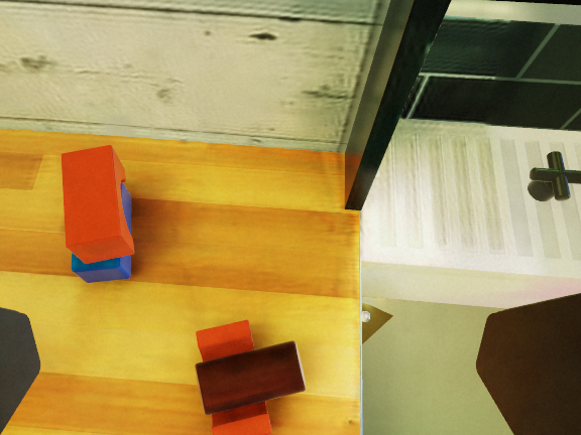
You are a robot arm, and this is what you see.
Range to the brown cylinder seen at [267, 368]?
23.7 centimetres
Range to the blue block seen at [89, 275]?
27.2 centimetres
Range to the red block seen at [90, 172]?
25.4 centimetres
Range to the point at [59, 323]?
27.7 centimetres
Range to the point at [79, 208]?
24.5 centimetres
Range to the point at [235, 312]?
28.6 centimetres
